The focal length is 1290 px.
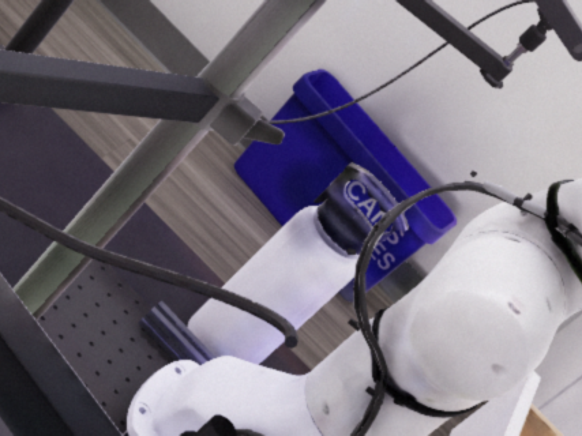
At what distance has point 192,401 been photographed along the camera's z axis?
46.18 inches

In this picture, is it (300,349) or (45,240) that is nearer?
(45,240)

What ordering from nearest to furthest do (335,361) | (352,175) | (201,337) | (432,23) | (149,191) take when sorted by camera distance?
(149,191)
(335,361)
(352,175)
(201,337)
(432,23)

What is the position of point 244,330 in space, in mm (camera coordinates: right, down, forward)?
(-49, 119, 1360)

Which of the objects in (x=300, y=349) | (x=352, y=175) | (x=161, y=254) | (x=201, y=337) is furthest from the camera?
(x=300, y=349)

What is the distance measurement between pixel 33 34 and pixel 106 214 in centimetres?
66.2

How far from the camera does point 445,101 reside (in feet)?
10.169

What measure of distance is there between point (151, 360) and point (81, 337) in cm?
8.6

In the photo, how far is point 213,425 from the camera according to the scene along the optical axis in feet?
1.444

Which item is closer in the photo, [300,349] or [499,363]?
[499,363]

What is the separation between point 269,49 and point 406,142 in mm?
2432

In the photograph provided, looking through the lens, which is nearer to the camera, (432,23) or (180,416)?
(180,416)

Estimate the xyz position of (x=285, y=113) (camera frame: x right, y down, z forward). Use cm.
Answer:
(-1.3, -25.1, 310.3)

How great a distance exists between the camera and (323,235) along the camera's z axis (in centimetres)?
130.3

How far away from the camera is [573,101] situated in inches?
117.76

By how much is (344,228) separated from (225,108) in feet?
1.737

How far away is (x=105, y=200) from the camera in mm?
833

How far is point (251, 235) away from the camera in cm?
308.5

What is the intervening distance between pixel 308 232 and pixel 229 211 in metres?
1.791

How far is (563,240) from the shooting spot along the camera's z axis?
1.041 m

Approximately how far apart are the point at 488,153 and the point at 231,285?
1.829m

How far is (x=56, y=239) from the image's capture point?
44.3 centimetres

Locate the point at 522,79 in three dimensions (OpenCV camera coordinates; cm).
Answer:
(54.2, -32.3, 301.5)
